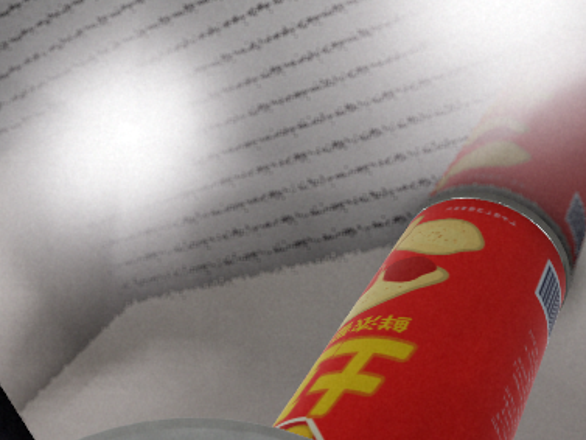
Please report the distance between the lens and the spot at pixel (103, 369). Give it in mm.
Around 527 millimeters.

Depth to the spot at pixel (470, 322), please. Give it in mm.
Around 287 millimeters.

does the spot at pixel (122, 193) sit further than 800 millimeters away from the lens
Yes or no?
No.

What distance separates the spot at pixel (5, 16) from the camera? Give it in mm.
Around 419 millimeters.

